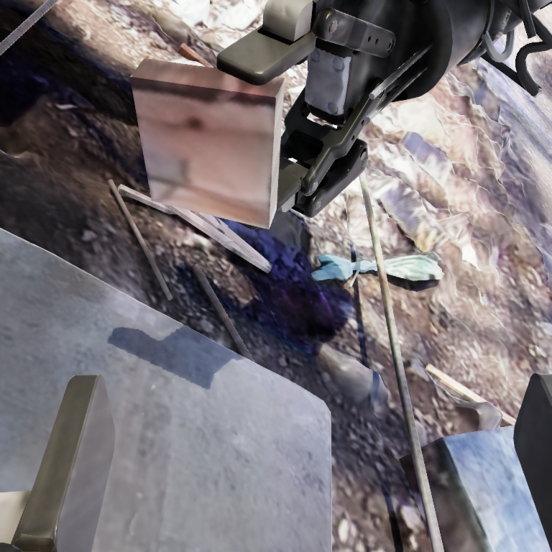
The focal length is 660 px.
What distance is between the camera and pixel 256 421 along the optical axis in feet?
1.393

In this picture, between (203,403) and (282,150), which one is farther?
(203,403)

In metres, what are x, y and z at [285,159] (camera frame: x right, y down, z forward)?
(0.005, -0.057, 0.323)

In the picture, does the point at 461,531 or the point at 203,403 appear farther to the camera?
the point at 461,531

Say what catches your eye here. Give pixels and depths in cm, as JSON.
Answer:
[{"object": "long grey rod", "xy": [19, 29], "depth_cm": 68.5}, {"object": "pale wood slat", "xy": [437, 373], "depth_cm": 84.0}, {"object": "long thin rod", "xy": [426, 502], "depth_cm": 55.6}, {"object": "thin light-grey rod", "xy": [162, 284], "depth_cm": 60.9}, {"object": "rippled rod", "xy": [203, 279], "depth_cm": 66.0}]

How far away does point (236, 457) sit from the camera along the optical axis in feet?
1.296

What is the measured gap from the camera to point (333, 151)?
31.7cm

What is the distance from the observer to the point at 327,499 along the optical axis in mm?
420

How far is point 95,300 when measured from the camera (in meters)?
0.406

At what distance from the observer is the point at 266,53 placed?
244mm

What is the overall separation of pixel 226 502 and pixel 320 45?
0.246 meters

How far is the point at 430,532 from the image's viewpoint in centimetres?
53.9

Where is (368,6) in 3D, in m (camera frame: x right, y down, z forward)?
(0.040, -0.118, 0.288)

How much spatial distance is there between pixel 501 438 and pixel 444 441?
10.3cm

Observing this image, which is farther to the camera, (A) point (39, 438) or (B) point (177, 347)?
(B) point (177, 347)

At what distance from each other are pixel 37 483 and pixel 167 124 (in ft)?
0.559

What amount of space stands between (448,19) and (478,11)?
31 mm

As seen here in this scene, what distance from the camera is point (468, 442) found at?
664 millimetres
